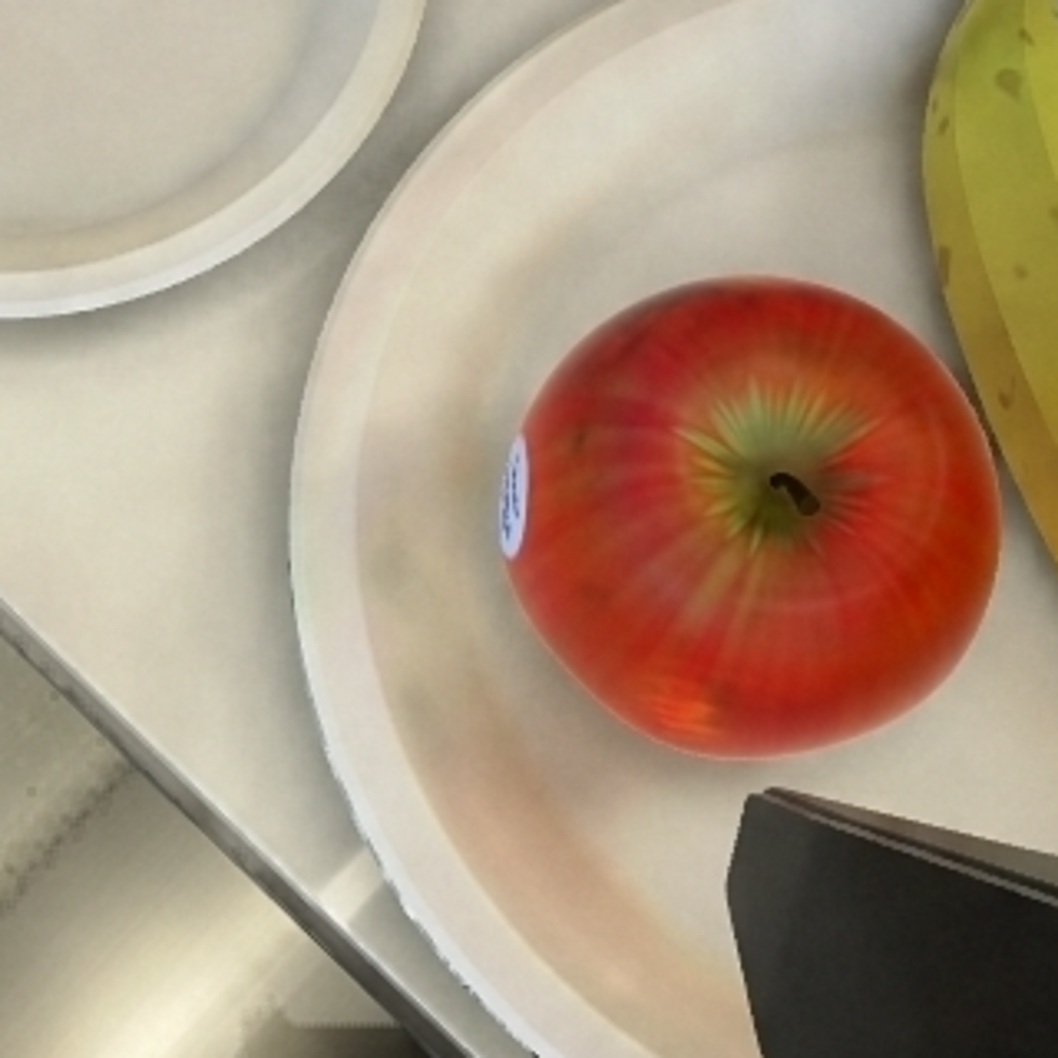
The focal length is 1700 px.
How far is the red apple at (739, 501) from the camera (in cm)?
24.5
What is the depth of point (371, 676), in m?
0.277
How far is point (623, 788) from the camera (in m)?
0.286
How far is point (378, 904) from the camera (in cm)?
28.7
